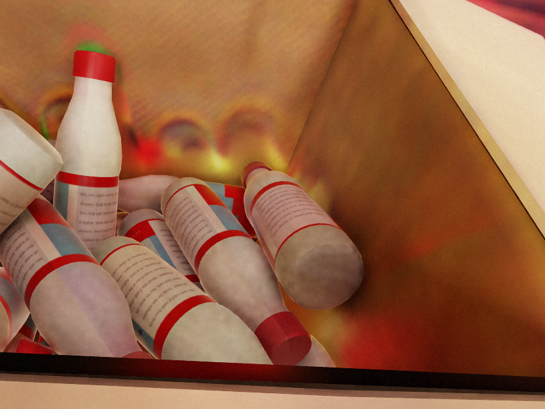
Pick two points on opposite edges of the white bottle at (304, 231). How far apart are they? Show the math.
Physical span ≈ 3.9 cm
Opposite edges: (267, 259), (328, 214)
Span in pixels = √((328 - 267)² + (259 - 214)²) = 76 px
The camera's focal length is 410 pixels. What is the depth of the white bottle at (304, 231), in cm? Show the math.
Distance from the camera = focal length × physical span / span in pixels = 410 × 3.9 / 76 = 21.0 cm
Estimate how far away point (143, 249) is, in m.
0.23
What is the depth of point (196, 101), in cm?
27.7
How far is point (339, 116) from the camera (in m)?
0.23
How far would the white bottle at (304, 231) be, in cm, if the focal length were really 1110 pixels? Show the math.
Distance from the camera = focal length × physical span / span in pixels = 1110 × 3.9 / 76 = 57.0 cm
